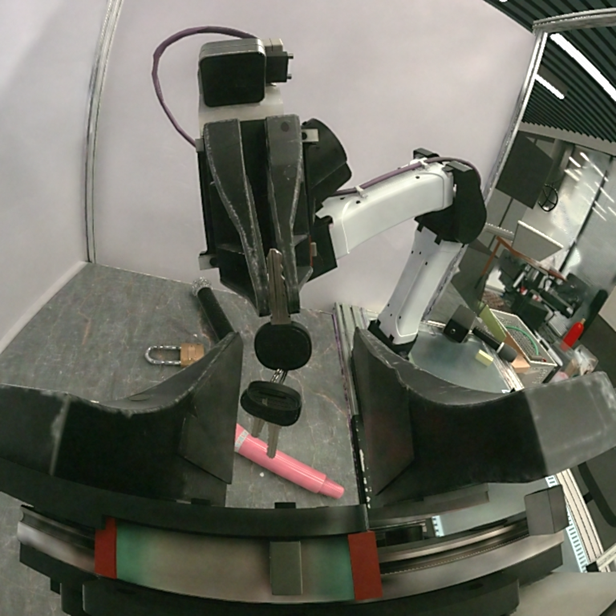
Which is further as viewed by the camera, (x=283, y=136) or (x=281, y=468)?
(x=281, y=468)

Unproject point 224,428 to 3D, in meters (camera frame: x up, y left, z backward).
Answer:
(-0.045, 0.031, -0.108)

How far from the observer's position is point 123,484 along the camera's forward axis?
1.75 inches

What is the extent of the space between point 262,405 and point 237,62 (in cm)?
20.0

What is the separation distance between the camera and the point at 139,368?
0.513 metres

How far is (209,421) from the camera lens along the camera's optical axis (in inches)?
3.72

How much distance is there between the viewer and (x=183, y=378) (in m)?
0.090

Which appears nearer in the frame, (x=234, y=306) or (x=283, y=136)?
(x=283, y=136)

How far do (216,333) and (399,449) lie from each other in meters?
0.575

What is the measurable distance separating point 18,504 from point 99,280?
568 mm

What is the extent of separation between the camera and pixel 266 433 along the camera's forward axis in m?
0.489

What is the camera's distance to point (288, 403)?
147 millimetres

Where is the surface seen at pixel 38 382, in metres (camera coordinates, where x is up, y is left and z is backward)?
(-0.131, 0.475, -0.403)

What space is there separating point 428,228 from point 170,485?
44.8 centimetres

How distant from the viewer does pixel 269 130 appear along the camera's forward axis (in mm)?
162

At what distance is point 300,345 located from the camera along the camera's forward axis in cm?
14.2

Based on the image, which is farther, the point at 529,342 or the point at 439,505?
the point at 529,342
